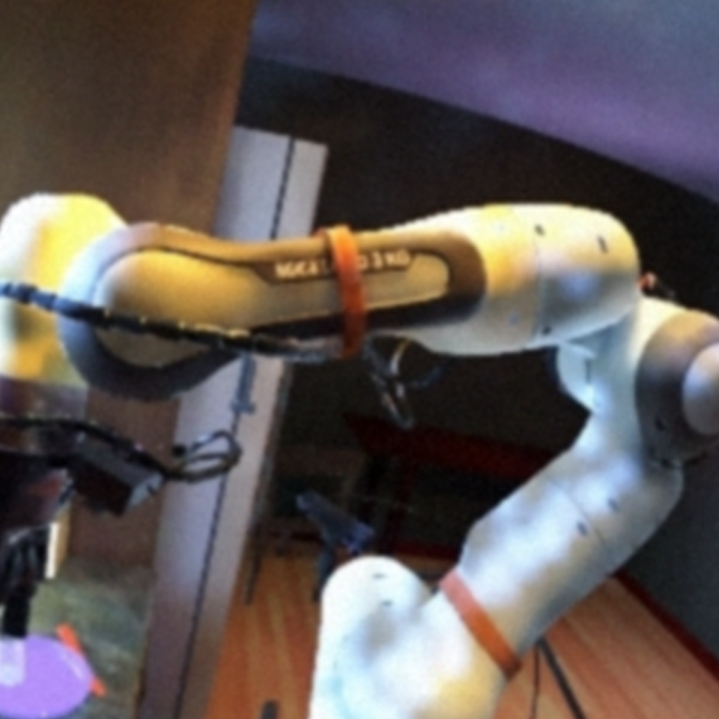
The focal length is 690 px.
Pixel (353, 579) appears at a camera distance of 24.0 in.
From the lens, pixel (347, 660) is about 20.7 in away.
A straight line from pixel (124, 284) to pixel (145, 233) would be 1.4 in long.
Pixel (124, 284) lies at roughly 13.5 in from the camera.
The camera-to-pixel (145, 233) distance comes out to 14.1 in.
